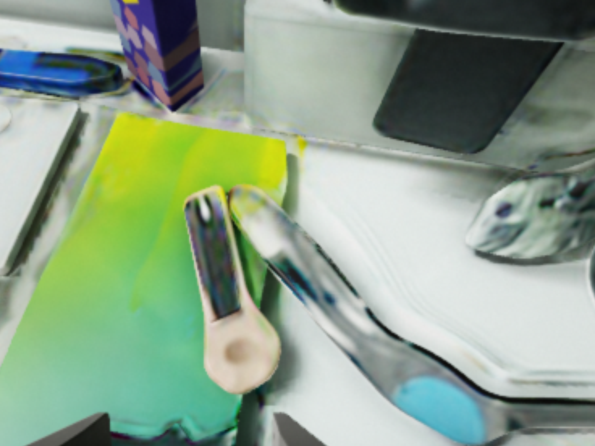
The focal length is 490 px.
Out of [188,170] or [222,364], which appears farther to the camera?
[188,170]

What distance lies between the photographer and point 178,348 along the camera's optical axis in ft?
0.501

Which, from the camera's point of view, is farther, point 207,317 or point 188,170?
point 188,170

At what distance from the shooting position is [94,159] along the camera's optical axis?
0.622 ft

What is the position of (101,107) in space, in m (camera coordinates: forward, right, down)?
(0.203, -0.085, -0.050)

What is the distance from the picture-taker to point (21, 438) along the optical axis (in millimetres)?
134

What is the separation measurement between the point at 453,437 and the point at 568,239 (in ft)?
0.269

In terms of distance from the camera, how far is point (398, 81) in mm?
165

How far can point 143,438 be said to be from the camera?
0.446 feet

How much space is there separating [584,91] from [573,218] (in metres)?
0.042

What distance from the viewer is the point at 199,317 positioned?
0.159 meters

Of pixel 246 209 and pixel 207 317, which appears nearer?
pixel 207 317

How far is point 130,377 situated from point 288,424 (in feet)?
0.236

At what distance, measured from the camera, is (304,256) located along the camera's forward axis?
0.169 m

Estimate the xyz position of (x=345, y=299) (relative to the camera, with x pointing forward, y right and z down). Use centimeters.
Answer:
(16.5, 1.5, 2.5)

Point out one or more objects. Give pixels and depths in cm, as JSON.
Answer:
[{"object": "blue utility knife", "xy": [5, 73], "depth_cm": 20.5}]

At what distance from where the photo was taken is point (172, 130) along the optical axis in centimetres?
19.7

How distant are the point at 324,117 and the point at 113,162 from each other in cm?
8.5
